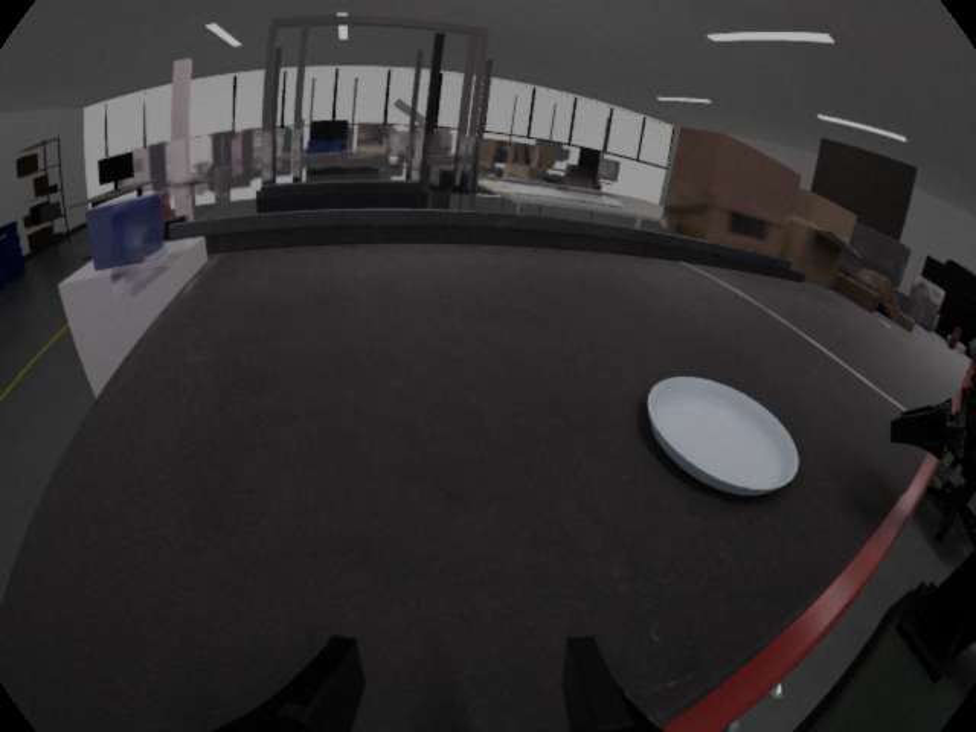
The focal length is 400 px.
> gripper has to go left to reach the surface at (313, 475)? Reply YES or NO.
YES
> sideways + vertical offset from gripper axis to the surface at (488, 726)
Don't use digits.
right: nine millimetres / down: one hundred four millimetres
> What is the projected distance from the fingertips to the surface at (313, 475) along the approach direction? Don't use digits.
one hundred eighty-two millimetres
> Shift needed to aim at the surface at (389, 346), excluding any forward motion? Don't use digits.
left: one hundred twelve millimetres / up: sixty-nine millimetres
